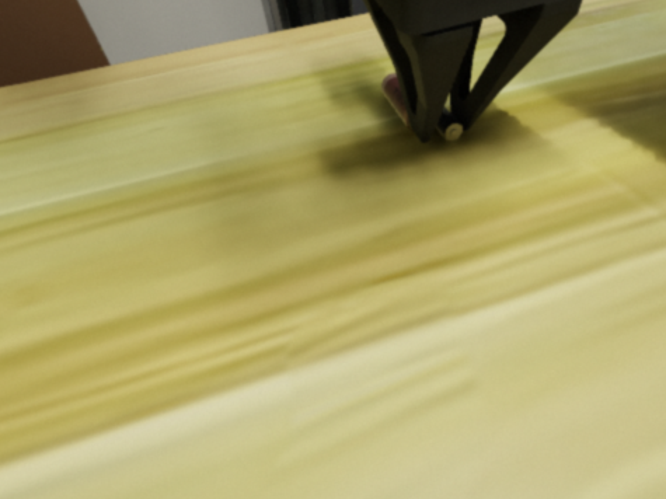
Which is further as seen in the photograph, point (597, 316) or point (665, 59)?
point (665, 59)

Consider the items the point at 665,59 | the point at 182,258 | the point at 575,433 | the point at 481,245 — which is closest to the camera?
the point at 575,433

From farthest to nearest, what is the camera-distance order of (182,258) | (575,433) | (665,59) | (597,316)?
(665,59), (182,258), (597,316), (575,433)

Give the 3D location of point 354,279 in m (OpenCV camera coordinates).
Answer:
(0.008, 0.011, 0.156)

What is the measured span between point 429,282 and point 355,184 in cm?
7.0

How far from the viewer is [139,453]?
122 millimetres

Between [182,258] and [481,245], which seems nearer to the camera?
[481,245]

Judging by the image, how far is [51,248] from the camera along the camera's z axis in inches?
7.82

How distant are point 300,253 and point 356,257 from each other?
23 mm

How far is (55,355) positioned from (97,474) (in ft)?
0.168

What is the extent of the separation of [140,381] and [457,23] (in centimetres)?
15.2

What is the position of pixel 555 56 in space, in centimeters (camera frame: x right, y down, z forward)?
(14.8, -12.8, 27.2)

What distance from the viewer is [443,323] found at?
136mm

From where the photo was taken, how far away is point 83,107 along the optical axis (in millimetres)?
316

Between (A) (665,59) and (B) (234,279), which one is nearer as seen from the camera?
(B) (234,279)

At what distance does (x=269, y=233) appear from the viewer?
18.3 cm

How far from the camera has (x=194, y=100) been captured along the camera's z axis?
29.9 cm

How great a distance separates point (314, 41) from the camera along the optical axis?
356 millimetres

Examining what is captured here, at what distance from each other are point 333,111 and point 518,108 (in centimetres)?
10.6

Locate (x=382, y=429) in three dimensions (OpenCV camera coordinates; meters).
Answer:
(0.014, 0.049, 0.114)

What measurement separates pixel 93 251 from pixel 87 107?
0.171m

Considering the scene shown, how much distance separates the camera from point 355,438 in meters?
0.114

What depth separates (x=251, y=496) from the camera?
0.108 meters
